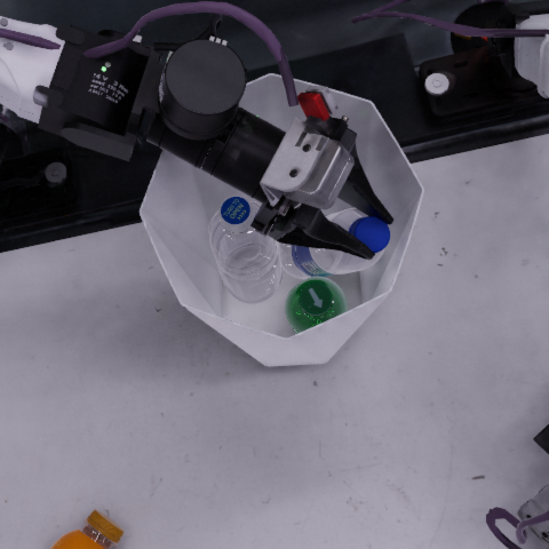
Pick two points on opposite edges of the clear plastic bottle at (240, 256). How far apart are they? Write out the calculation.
Real size ≈ 6.1 cm
Edge pixels: (217, 264), (277, 244)
Size in pixels = √((277 - 217)² + (264 - 244)²) = 63 px
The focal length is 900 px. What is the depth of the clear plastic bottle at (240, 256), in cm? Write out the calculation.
Distance from the camera = focal length × real size / size in pixels = 900 × 6.1 / 63 = 87.1 cm
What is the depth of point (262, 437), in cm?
94.6
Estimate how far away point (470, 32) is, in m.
0.821
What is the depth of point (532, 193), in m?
0.977
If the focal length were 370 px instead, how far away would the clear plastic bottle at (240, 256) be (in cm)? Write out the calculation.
Distance from the camera = focal length × real size / size in pixels = 370 × 6.1 / 63 = 35.8 cm
